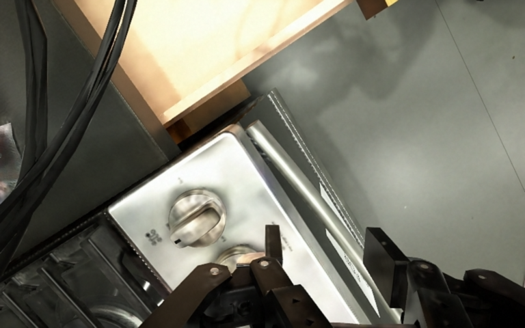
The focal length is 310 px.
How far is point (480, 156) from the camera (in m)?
1.13
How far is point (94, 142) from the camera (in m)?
0.35
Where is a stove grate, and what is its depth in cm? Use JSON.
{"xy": [45, 267], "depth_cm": 28.1}
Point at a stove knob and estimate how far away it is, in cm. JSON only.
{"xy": [199, 225], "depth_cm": 24.8}
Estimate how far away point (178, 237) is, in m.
0.25
